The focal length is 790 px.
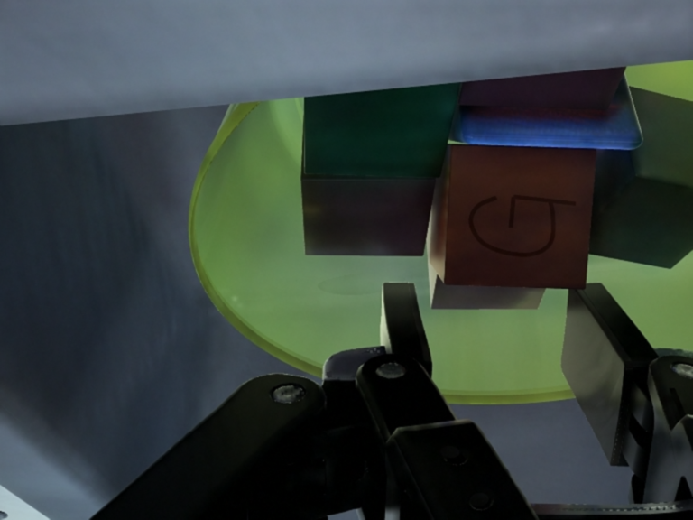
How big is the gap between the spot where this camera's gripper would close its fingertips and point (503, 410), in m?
0.047

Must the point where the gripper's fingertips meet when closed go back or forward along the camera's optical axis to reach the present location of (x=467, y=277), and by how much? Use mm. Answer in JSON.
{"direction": "back", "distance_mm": 34}

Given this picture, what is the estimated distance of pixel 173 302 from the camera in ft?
0.686

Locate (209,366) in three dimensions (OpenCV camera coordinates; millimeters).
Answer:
(-39, 30, 223)

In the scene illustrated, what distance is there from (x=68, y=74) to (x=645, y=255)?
0.440 feet

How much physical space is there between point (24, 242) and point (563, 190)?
91 mm

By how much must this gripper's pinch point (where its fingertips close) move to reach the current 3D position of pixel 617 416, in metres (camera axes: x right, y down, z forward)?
(0.017, 0.014, -0.034)

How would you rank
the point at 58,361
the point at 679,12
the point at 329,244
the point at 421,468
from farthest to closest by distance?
the point at 329,244 > the point at 58,361 > the point at 421,468 > the point at 679,12

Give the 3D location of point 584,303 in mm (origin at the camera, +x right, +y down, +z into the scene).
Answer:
(48, 9, 160)

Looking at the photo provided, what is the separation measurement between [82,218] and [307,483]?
6.8 centimetres

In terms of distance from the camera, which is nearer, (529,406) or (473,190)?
(473,190)

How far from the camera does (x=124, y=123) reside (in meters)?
0.173

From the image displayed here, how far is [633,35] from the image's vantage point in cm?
6.3

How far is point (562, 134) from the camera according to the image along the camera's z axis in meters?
0.129

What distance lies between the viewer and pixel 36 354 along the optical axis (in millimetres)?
129

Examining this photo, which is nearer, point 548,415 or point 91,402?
point 91,402

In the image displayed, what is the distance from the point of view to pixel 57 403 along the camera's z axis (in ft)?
0.444

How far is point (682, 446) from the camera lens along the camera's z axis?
10.4cm

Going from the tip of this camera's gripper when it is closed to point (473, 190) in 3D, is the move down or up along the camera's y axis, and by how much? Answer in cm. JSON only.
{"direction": "up", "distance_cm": 2.6}

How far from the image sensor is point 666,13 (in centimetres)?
6.1

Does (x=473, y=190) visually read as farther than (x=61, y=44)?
Yes

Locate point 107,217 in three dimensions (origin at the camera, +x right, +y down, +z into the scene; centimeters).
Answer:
(-5.0, -0.9, 16.6)

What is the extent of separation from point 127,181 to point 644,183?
0.111m

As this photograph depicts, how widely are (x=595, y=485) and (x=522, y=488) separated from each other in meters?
0.019

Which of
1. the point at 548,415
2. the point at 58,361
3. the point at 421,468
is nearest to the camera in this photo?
the point at 421,468

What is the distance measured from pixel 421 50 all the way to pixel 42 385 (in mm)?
95

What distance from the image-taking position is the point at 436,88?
128 mm
